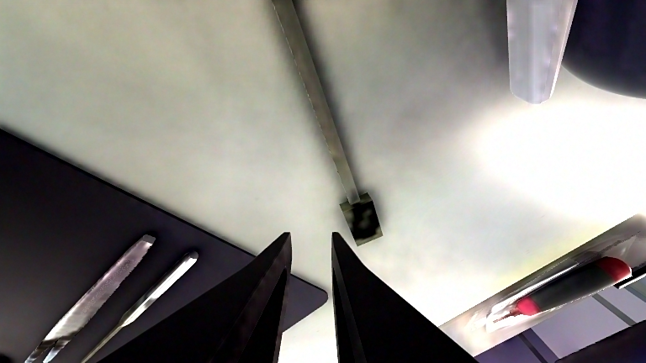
[INFO] the metal tweezers at x=103, y=291 depth value: 13cm
[INFO] the brush at x=361, y=207 depth: 14cm
[INFO] spatial distance the metal tweezers at x=103, y=291 to the surface at x=551, y=51: 25cm
[INFO] the surface at x=621, y=144 observed depth: 17cm
[INFO] estimated depth of the surface at x=551, y=51: 7cm
[INFO] depth of the surface at x=426, y=336: 4cm
[INFO] spatial distance the brush at x=361, y=207 to the surface at x=195, y=103: 11cm
